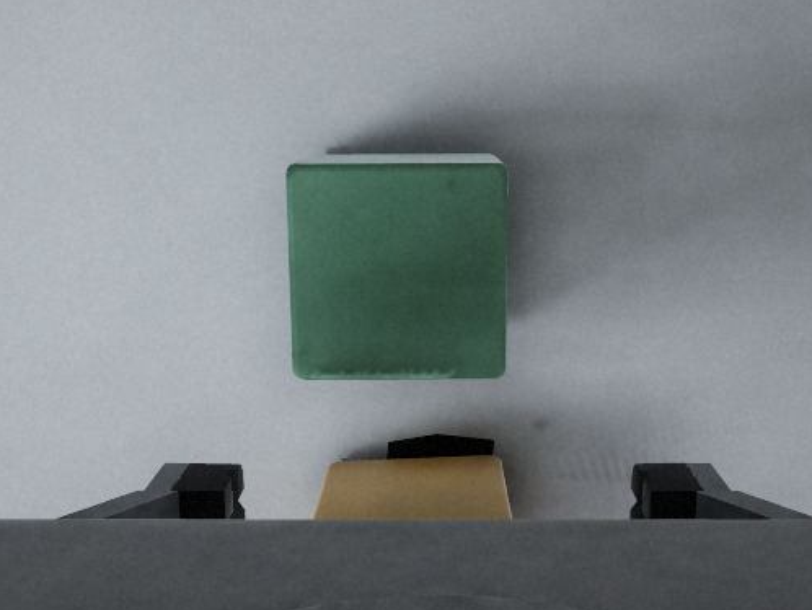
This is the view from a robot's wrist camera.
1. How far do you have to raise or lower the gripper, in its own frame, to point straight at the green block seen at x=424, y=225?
Go 0.05 m up.
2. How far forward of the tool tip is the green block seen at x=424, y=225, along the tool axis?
Estimated 0.03 m.
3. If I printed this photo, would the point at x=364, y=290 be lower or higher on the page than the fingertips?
In the photo, the point at x=364, y=290 appears higher than the fingertips.
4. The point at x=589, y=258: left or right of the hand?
Right, that's it.
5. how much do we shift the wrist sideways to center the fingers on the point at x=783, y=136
Roughly 0.09 m to the right.
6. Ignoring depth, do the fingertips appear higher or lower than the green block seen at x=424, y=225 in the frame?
In the frame, the fingertips appear lower than the green block seen at x=424, y=225.
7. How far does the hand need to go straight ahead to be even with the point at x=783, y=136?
0.08 m more.
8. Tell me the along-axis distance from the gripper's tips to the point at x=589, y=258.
About 0.07 m along the axis.
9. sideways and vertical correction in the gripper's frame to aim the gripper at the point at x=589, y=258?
Go 0.04 m to the right and 0.04 m up.
